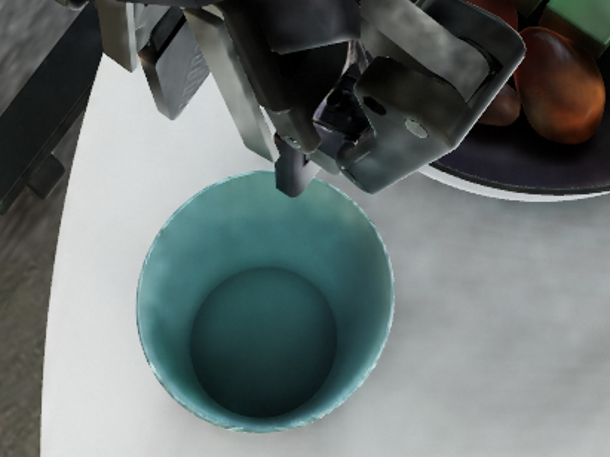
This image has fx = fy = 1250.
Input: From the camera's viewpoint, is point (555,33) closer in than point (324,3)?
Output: no
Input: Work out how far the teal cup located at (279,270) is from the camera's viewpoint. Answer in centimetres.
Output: ~46.0 centimeters
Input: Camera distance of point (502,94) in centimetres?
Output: ~46.6 centimeters
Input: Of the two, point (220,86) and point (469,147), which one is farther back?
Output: point (469,147)
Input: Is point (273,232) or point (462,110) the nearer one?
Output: point (462,110)
